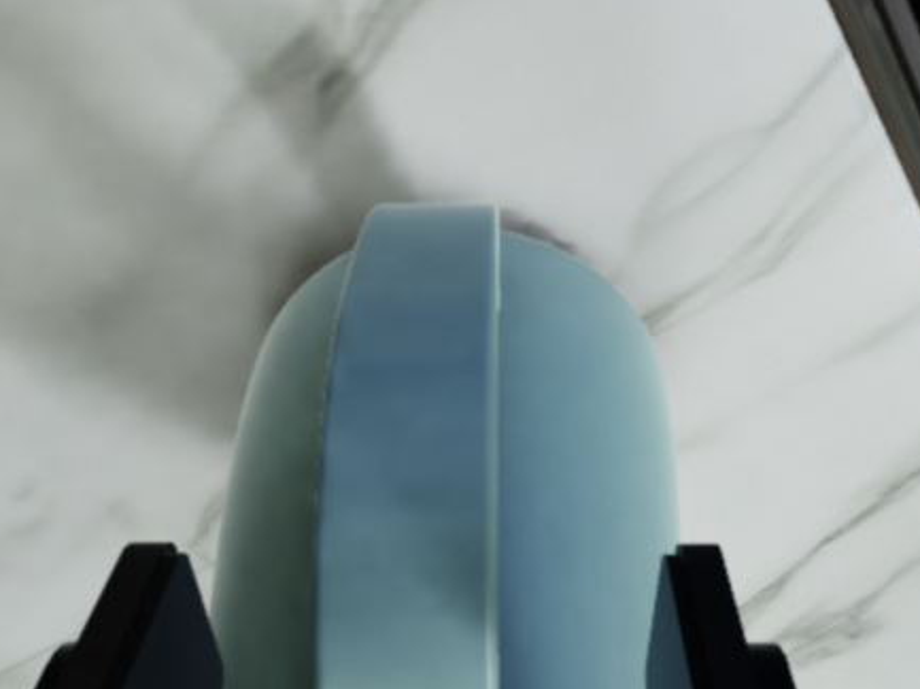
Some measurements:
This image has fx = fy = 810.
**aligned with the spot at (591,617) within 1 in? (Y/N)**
N

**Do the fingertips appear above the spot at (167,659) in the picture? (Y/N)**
Y

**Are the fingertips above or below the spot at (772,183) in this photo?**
below

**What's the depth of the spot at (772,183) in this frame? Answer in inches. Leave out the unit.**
9.9

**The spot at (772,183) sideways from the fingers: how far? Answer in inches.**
3.7 right

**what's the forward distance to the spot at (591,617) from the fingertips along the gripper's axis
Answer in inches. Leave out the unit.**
0.9

